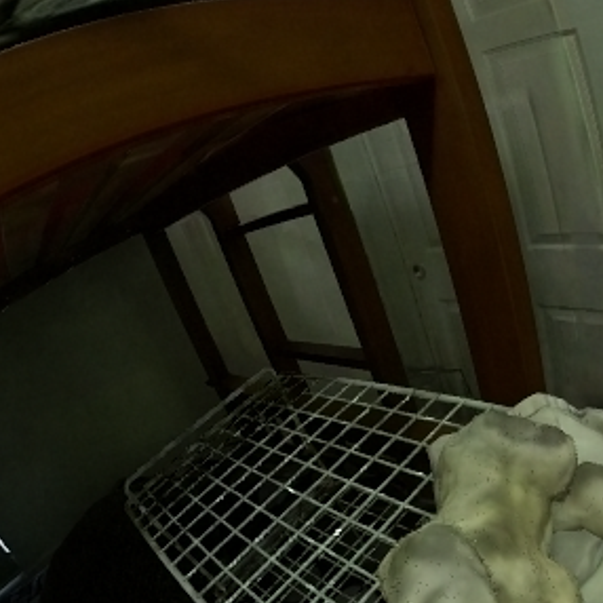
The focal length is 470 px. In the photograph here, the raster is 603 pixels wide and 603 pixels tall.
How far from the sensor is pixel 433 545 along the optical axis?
135mm

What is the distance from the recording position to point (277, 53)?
1.065 ft

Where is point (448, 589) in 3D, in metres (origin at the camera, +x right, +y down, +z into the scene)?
(0.043, 0.085, 0.117)

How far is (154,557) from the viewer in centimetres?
67.7

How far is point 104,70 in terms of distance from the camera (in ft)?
0.848

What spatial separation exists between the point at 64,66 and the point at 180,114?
0.083 meters

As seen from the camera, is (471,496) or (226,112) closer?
(471,496)

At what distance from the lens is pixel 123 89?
26.6 centimetres

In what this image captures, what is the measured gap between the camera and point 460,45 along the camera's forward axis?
41.2 cm

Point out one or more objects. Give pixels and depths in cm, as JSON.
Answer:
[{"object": "cream plush bear", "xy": [498, 563], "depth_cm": 14.9}]

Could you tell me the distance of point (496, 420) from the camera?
210 mm

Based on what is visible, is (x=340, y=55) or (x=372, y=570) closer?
(x=340, y=55)

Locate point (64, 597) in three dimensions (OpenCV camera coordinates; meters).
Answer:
(-0.448, 0.474, 0.646)

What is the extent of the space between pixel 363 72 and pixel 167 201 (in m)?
0.763

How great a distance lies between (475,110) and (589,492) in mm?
373

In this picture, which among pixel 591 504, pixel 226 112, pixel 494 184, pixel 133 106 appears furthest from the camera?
pixel 494 184

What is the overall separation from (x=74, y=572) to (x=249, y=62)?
84.0 centimetres

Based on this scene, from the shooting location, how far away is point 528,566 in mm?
148
